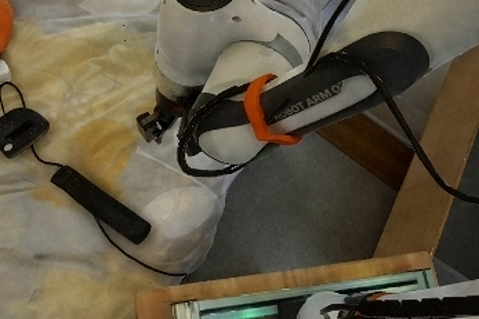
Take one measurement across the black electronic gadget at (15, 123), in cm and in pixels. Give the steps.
Actual span ≈ 7.4 cm
Edge pixels: (7, 112), (30, 144)
Span in the image = √((30 - 7)² + (144 - 112)²) = 39 px
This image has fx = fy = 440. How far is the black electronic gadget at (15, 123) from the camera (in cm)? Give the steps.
Distance = focal length × actual span / span in the image = 440 × 7.4 / 39 = 83.5 cm
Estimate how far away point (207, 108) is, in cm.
44.6
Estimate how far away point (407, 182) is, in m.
1.251
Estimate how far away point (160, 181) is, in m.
0.867
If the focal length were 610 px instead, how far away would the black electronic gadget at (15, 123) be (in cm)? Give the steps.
Distance = focal length × actual span / span in the image = 610 × 7.4 / 39 = 115.7 cm
